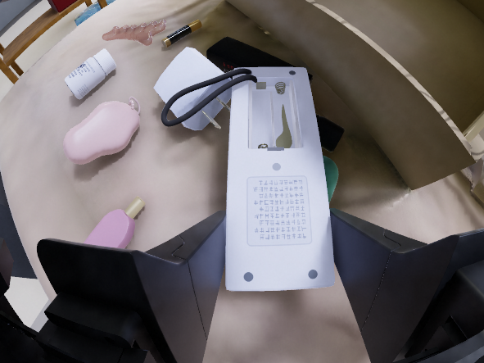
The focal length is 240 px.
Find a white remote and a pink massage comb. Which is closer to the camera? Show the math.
White remote: at (282, 162), depth ≈ 10.9 cm
Pink massage comb: at (144, 30), depth ≈ 19.9 cm
Compare the depths: 10.9 < 19.9
Closer: white remote
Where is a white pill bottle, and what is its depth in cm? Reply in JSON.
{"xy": [92, 75], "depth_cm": 16.5}
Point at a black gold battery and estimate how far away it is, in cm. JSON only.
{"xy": [191, 25], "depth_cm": 19.8}
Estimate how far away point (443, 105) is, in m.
0.135
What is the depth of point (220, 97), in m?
0.146
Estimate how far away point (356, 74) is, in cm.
10.2
